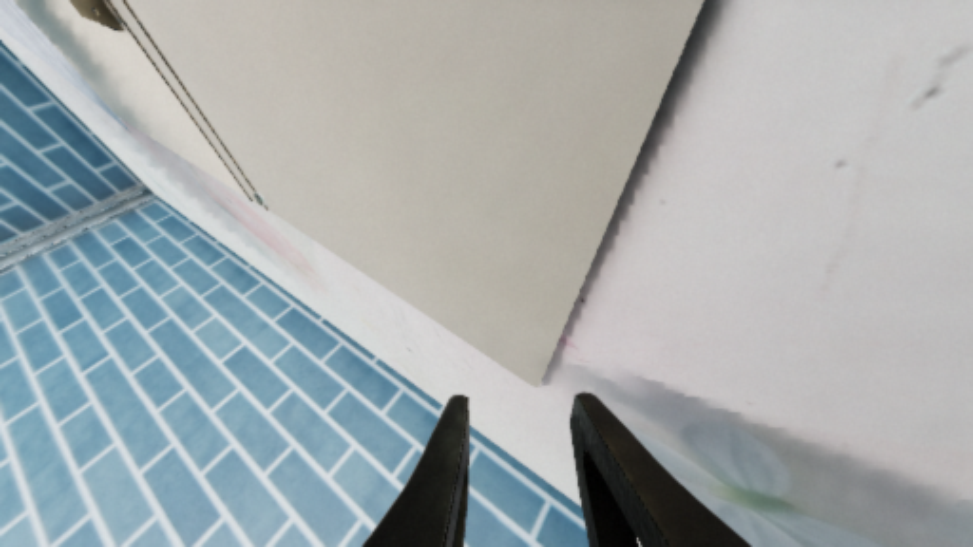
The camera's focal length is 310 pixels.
The end effector points straight at the surface at (x=419, y=101) after shifting twenty-six millimetres left and seventy-nine millimetres up.
Counting only the direction the gripper points, the surface at (x=502, y=509) is ahead of the jaw tips by one hundred fifteen millimetres.
To be level with the surface at (x=550, y=380), the gripper must still advance forty-eight millimetres.
To grasp the surface at (x=550, y=380), the jaws have to slide right.
Looking down the gripper's axis, the fingertips are behind the surface at (x=419, y=101) by twenty-six millimetres.
The TCP, moving up or down in the tool frame to center on the surface at (x=502, y=509), needs to go two hundred ninety-one millimetres down.
